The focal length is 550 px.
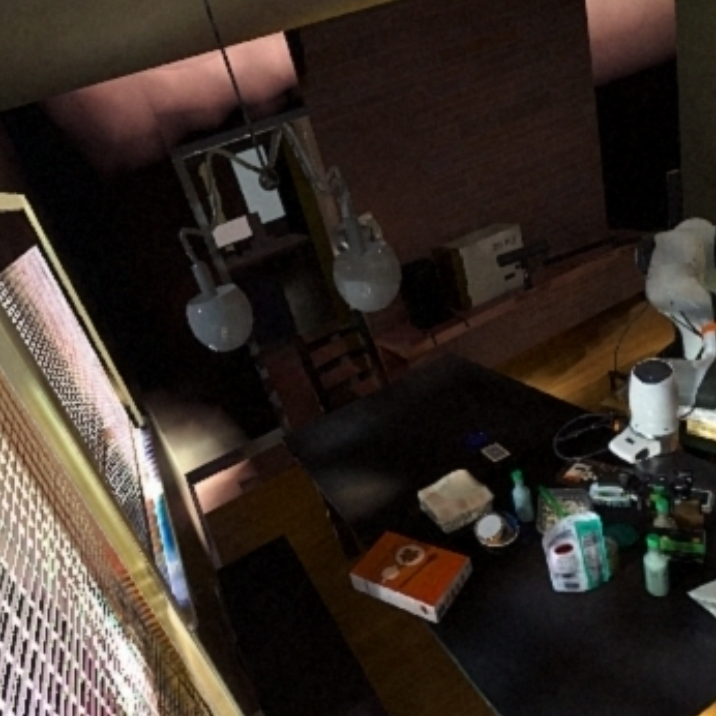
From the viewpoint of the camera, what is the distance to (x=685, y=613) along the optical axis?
4.037 ft

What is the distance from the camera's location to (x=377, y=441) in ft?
7.391

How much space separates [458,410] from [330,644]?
102.0cm

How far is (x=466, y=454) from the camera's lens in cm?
200.1

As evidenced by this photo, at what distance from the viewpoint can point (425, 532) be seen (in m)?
1.698

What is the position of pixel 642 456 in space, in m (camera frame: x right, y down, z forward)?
(0.574, 0.205, 1.124)

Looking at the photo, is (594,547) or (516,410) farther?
(516,410)

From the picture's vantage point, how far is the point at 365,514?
1.862m

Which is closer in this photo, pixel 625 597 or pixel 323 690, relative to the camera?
pixel 625 597

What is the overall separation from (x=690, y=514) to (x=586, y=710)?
53.0cm

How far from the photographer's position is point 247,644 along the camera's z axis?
1849 millimetres

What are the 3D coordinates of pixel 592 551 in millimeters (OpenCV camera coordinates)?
(565, 474, 1327)

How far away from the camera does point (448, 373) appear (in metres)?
2.610

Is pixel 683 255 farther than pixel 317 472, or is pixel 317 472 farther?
pixel 317 472

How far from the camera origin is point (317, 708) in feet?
5.140

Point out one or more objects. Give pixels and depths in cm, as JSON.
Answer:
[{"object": "orange cardboard box", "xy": [396, 576], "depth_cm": 150.0}]

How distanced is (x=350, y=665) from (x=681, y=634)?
3.075 ft

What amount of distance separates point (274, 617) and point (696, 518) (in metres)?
1.372
